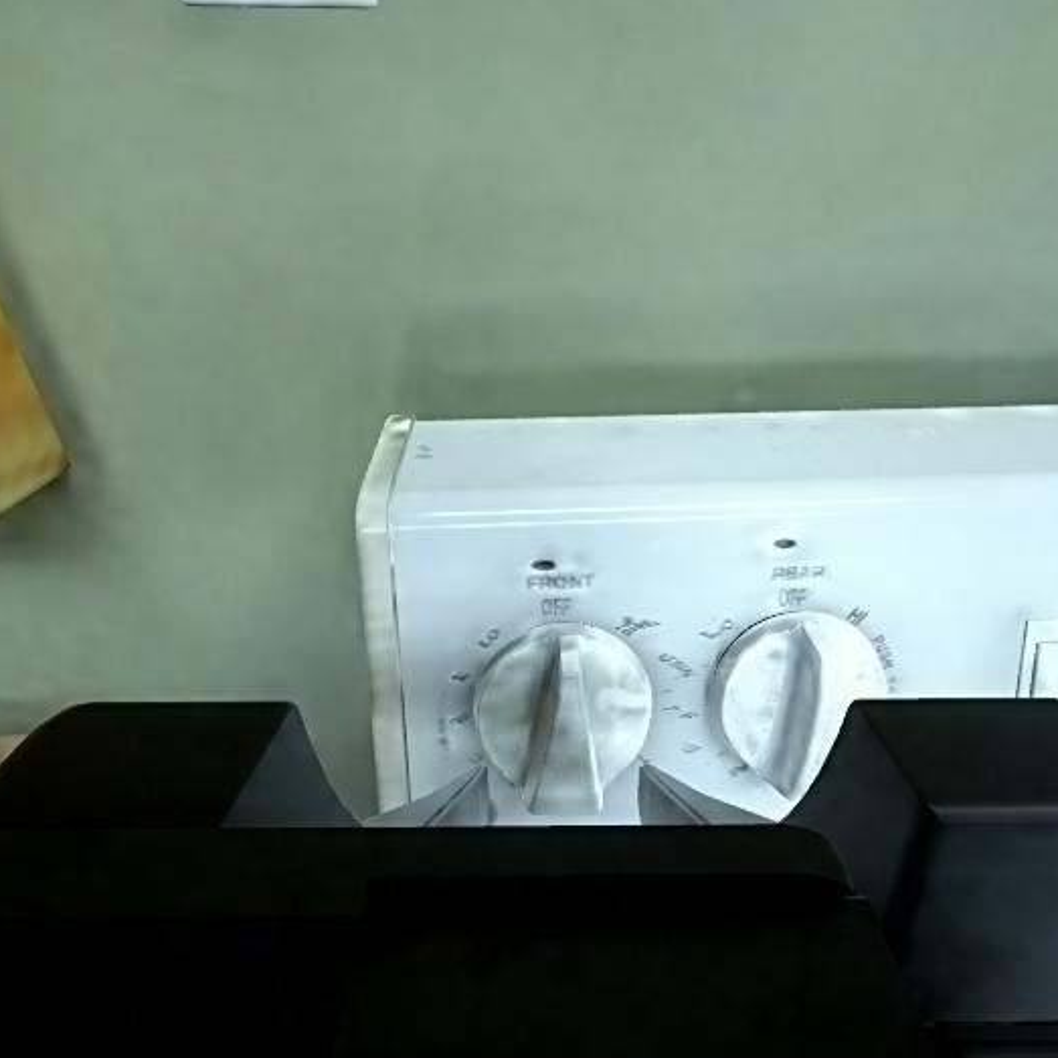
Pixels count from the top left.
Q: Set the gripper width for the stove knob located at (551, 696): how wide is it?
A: roughly 2.1 in
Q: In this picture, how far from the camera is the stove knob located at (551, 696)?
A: roughly 6.5 in
